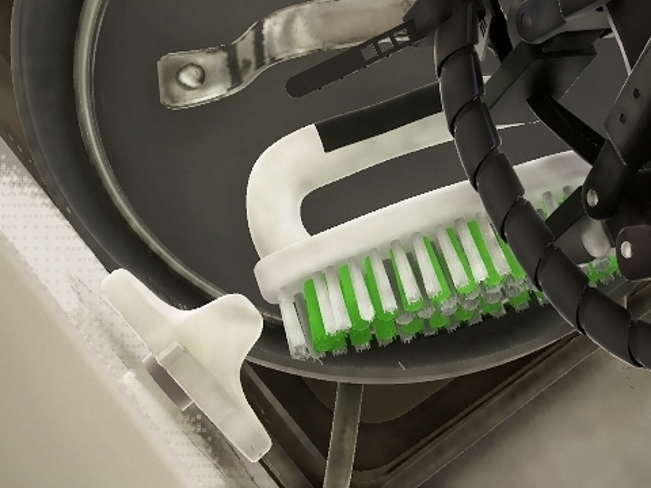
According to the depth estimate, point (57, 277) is 0.727 m from the camera.
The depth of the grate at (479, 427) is 0.964 m.
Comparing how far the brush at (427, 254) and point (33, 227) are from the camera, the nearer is point (33, 227).
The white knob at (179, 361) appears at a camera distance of 0.724 m.
